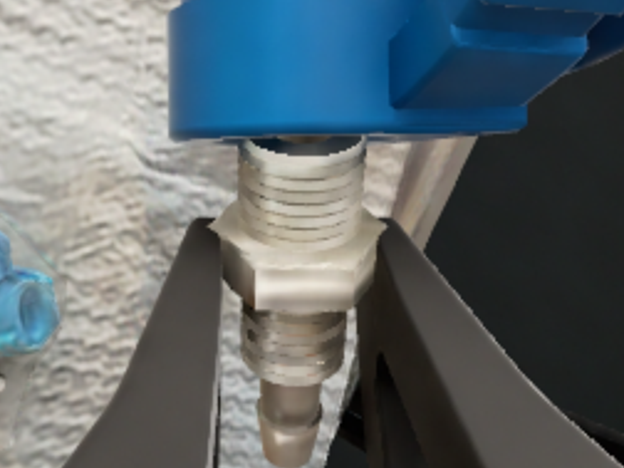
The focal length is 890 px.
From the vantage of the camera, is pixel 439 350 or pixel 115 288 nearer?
pixel 439 350

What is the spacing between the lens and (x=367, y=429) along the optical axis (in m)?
0.104

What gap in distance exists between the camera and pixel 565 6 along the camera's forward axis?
68mm

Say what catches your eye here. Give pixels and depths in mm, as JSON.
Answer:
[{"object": "white fitting", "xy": [298, 300], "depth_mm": 93}]

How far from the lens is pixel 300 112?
0.078m

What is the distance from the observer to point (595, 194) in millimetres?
1747

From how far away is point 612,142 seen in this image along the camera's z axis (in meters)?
1.754

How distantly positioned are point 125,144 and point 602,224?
5.354 feet

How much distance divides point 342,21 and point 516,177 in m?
1.594

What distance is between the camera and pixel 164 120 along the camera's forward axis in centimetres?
25.8

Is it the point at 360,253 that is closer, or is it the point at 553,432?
the point at 553,432

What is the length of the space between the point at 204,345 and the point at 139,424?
1.1 cm

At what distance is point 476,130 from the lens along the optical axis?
0.081m

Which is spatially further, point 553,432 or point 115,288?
point 115,288

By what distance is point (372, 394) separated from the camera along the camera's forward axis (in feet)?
0.329

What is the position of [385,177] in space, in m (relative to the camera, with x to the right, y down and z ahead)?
(0.024, -0.020, 0.305)

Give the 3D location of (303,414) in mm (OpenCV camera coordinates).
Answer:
(-1, 21, 108)
